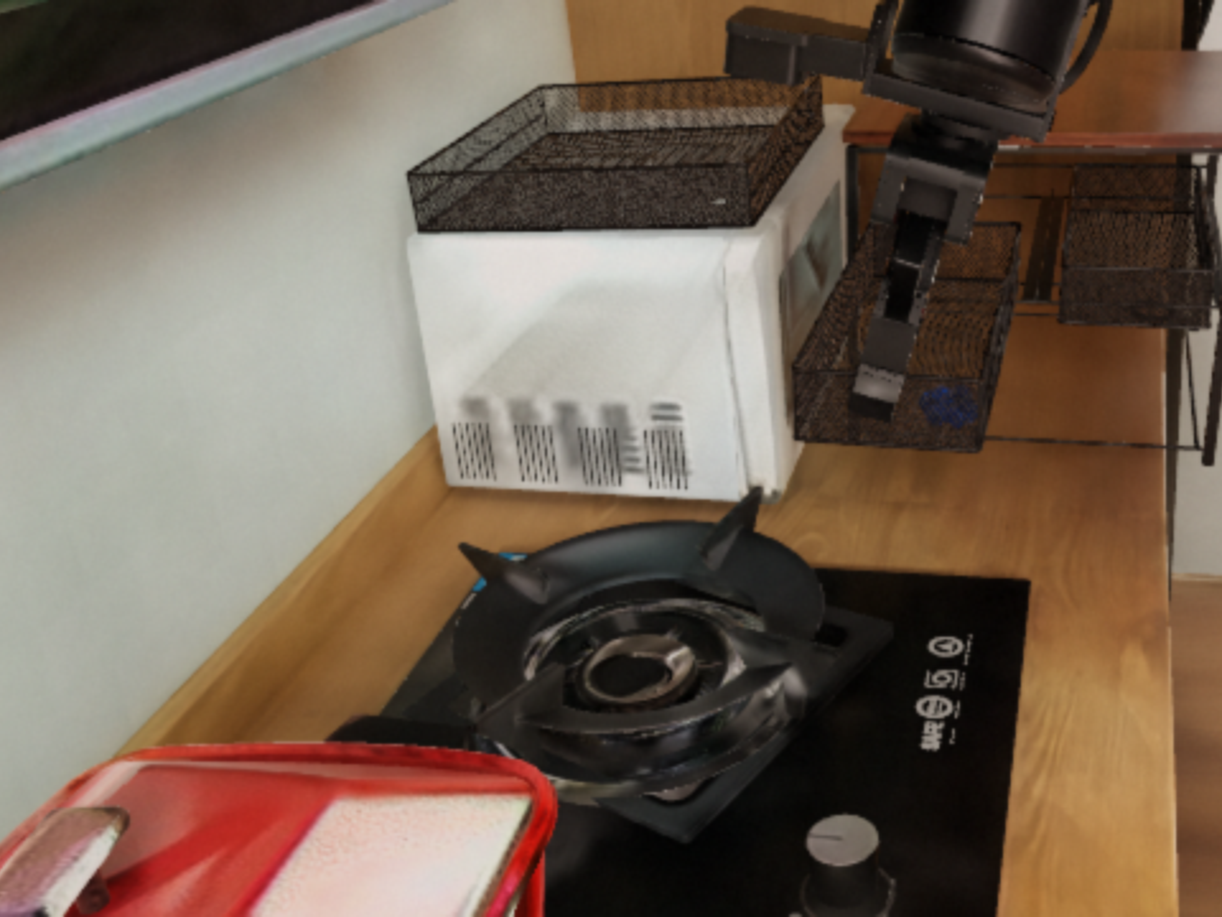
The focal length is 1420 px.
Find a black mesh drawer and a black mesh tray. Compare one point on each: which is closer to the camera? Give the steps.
Black mesh drawer: at (1131, 273), depth ≈ 108.8 cm
Black mesh tray: at (716, 143), depth ≈ 126.9 cm
Depths: 108.8 < 126.9
Closer to the camera: black mesh drawer
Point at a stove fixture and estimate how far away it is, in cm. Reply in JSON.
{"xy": [619, 556], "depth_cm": 99.5}
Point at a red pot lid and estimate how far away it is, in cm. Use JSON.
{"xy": [164, 811], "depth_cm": 53.4}
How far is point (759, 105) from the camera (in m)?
1.302
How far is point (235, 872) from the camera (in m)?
0.495
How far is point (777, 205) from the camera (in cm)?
109.3
